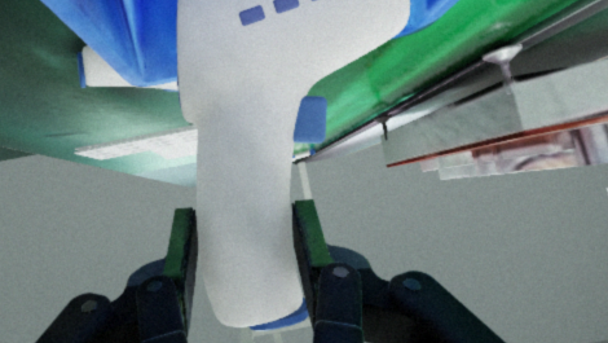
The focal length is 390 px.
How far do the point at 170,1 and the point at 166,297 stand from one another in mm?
130

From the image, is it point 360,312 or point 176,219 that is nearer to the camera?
point 360,312

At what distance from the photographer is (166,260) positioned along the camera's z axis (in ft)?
0.407

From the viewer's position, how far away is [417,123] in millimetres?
925

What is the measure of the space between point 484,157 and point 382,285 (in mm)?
785

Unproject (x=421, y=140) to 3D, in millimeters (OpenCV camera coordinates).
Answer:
(243, -68, 923)

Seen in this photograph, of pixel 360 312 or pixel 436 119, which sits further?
pixel 436 119

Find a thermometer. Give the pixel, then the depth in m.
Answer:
(230, 45), 0.135 m

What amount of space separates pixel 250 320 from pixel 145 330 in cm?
5.4

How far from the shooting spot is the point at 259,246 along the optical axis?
14.4 centimetres

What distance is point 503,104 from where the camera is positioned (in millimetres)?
659

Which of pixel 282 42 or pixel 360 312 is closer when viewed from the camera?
pixel 360 312

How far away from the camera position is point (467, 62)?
2.390 feet

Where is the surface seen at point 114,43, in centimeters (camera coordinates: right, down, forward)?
(-6.7, -4.5, 12.7)

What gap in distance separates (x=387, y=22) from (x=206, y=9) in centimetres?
6.5

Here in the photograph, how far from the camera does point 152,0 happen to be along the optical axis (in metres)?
0.167

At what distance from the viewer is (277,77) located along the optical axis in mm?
142

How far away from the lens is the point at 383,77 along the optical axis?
0.690 meters
